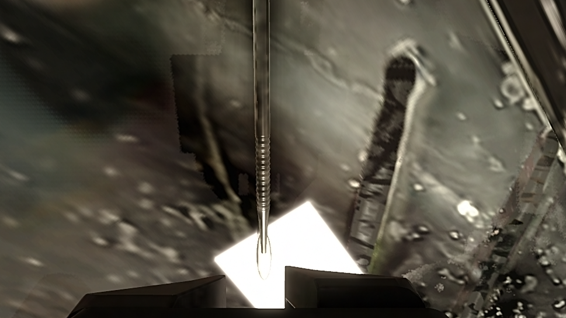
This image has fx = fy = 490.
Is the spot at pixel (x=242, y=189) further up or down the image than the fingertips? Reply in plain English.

In the image, the spot at pixel (x=242, y=189) appears further up.

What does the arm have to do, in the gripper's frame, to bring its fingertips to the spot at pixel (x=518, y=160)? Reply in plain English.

Relative to the jaws and in their own frame, the spot at pixel (x=518, y=160) is 0.096 metres right, 0.041 metres up and 0.018 metres forward.

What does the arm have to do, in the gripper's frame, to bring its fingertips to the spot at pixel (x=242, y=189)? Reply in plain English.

Relative to the jaws and in their own frame, the spot at pixel (x=242, y=189) is 0.005 metres left, 0.030 metres up and 0.020 metres forward.

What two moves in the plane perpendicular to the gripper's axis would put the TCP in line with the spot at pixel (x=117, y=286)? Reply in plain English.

The alignment correction needed for the spot at pixel (x=117, y=286) in gripper coordinates is 0.056 metres left and 0.013 metres down.

